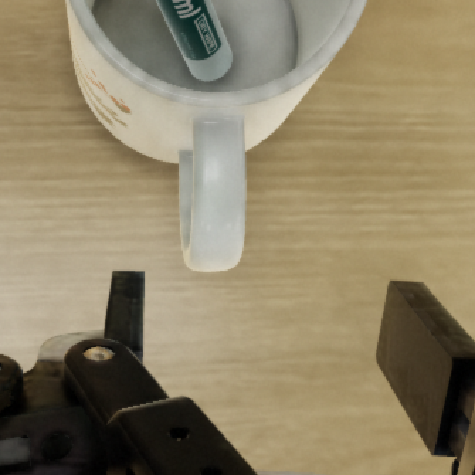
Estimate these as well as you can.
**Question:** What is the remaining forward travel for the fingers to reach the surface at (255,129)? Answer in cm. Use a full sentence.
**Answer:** Depth-wise, along the approach, the surface at (255,129) lies in front of the fingers by 9.1 centimeters.

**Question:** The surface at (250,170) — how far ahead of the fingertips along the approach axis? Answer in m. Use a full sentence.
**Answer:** Moving straight along its axis, the tool tip reaches the level of the surface at (250,170) after 0.144 meters.

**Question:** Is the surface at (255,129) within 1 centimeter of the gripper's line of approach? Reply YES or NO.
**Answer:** NO

